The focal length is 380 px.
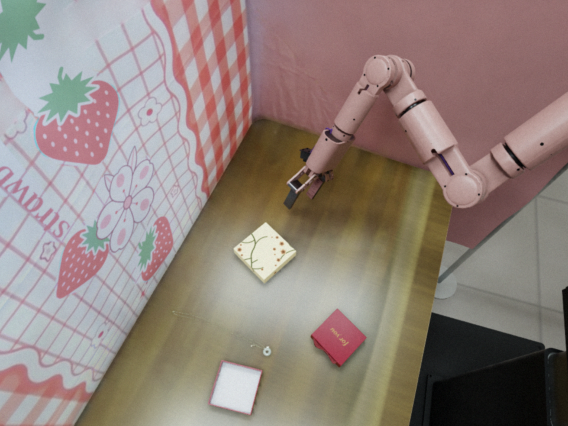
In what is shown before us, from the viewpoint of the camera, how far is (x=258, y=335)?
0.822 meters

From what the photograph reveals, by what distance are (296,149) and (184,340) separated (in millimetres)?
567

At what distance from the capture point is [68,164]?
18.91 inches

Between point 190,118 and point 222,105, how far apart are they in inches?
5.63

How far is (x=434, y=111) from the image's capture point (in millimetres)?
650

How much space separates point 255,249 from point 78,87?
51.0 centimetres

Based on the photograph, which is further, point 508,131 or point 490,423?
point 508,131

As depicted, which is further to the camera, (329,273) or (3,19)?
(329,273)

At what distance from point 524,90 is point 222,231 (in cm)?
73.4

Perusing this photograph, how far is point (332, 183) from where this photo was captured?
101.7 cm

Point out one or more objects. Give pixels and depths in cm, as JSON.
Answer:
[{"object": "red box lid", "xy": [340, 343], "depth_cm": 79.0}]

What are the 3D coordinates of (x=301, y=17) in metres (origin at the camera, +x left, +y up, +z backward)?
(-0.038, 0.417, -0.814)

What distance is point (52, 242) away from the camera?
0.488m

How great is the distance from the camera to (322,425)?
74.0cm

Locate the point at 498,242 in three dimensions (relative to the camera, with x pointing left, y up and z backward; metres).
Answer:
(-1.016, -0.141, -1.753)

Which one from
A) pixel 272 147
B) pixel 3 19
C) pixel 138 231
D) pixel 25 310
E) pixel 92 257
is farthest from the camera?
pixel 272 147

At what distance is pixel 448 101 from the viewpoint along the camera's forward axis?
33.63 inches

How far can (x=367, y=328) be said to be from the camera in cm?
83.0
